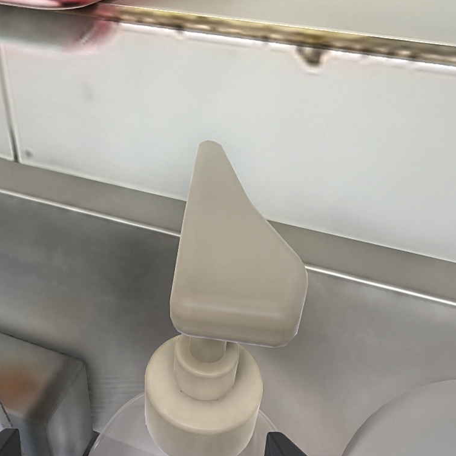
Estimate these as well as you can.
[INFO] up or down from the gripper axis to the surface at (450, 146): up
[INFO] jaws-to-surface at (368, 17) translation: 8 centimetres to the right, 9 centimetres up, 11 centimetres forward
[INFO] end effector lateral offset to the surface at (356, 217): 8 centimetres to the right
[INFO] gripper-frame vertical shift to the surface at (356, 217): 2 centimetres up
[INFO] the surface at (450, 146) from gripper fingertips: 13 centimetres
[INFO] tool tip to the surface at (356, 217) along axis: 9 centimetres
